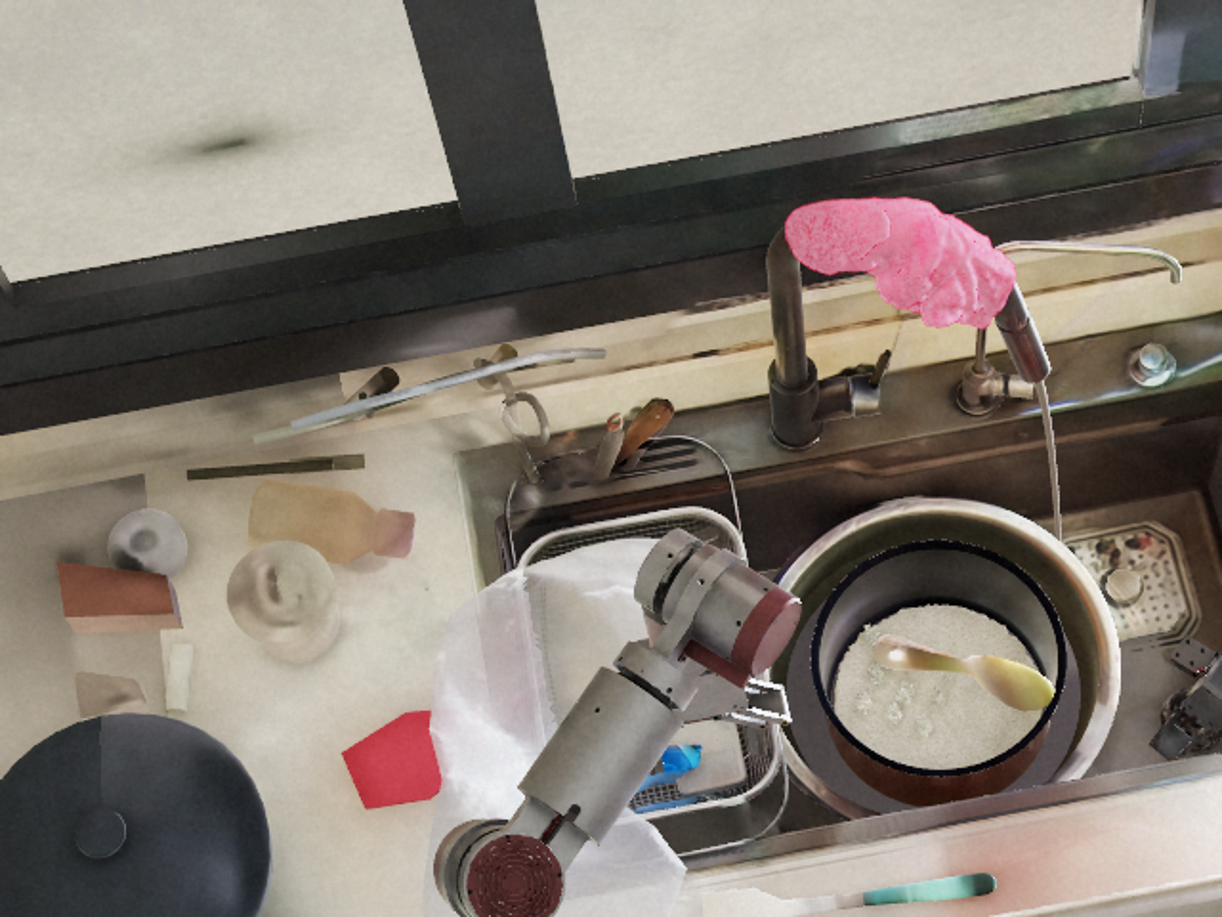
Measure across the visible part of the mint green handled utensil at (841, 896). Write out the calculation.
Actual size ≈ 25.4 cm
Edge pixels: (702, 906), (996, 887)
Size in pixels = sqrt((996 - 702)^2 + (906 - 887)^2) = 295 px
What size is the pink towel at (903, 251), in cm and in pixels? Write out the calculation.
Actual size ≈ 18.2 cm
Edge pixels: (806, 204), (1006, 302)
Size in pixels = sqrt((1006 - 806)^2 + (302 - 204)^2) = 223 px
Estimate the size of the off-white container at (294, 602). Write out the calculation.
Actual size ≈ 11.6 cm
Edge pixels: (244, 556), (332, 643)
Size in pixels = sqrt((332 - 244)^2 + (643 - 556)^2) = 124 px
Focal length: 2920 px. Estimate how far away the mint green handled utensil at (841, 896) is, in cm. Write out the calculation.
Depth = focal length * actual size / size in pixels = 2920 * 25.4 / 295 = 251.4 cm
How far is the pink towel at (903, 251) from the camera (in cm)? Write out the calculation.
Depth = focal length * actual size / size in pixels = 2920 * 18.2 / 223 = 238.3 cm
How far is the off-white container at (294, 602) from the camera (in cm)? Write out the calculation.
Depth = focal length * actual size / size in pixels = 2920 * 11.6 / 124 = 273.2 cm
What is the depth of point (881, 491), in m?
2.814
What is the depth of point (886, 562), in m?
2.760
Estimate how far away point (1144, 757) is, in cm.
279.4
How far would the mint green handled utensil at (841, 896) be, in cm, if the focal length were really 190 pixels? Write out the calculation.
Depth = focal length * actual size / size in pixels = 190 * 25.4 / 295 = 16.4 cm
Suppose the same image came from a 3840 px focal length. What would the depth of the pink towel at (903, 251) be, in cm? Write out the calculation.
Depth = focal length * actual size / size in pixels = 3840 * 18.2 / 223 = 313.4 cm
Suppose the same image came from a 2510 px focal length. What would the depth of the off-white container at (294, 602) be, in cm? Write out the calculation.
Depth = focal length * actual size / size in pixels = 2510 * 11.6 / 124 = 234.8 cm
